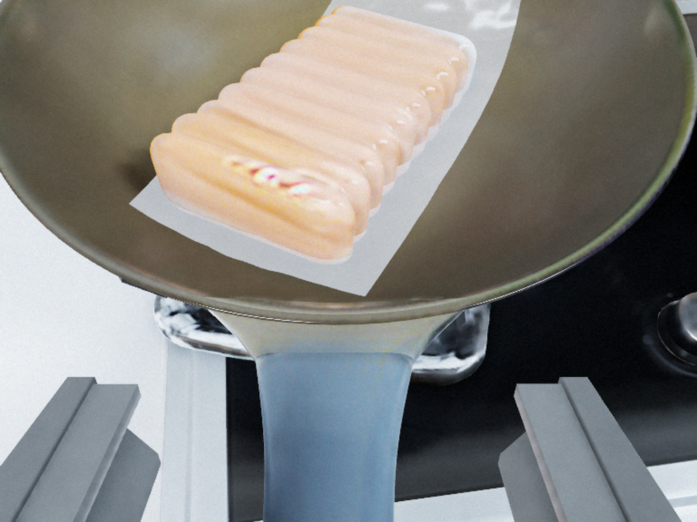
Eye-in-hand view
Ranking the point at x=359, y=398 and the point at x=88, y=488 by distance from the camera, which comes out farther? The point at x=359, y=398 is deeper.
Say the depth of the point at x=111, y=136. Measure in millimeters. About 300mm from the camera.
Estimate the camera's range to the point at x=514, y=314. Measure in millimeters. Close to 363mm.
